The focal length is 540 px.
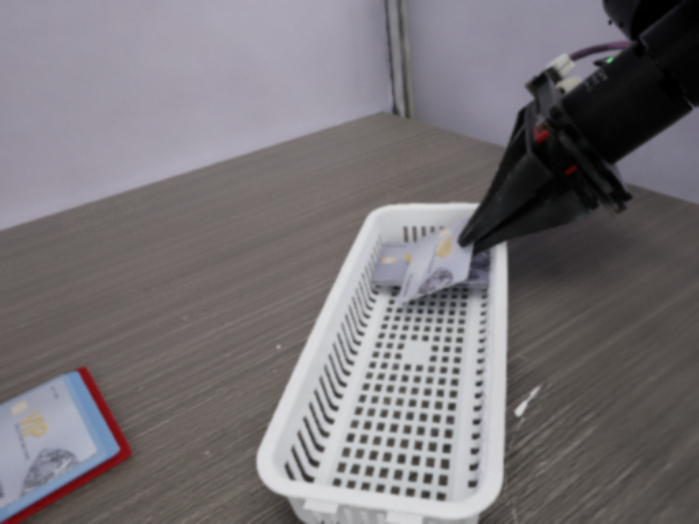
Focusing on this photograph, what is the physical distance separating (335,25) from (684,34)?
1.829 ft

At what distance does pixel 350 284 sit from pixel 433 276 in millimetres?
58

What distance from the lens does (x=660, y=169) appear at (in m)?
0.551

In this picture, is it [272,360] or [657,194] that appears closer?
[272,360]

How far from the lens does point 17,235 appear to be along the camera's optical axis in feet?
1.970

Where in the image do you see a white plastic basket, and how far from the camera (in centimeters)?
(310, 504), 21.9 centimeters

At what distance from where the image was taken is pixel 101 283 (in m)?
0.483

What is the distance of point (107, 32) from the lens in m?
0.633

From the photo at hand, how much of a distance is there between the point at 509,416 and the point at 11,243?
1.792 feet

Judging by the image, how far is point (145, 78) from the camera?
673 millimetres

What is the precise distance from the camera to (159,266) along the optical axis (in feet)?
1.625

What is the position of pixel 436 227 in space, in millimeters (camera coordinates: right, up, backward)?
(70, 28, -438)

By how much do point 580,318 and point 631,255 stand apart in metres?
0.093

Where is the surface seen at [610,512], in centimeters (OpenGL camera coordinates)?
(11.7, -11.2, -24.3)

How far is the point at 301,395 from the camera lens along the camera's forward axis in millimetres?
277

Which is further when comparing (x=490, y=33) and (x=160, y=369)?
(x=490, y=33)

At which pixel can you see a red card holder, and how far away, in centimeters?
(48, 423), 32.7 centimeters

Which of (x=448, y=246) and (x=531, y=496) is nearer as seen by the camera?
(x=531, y=496)

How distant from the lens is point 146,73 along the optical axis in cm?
67.2
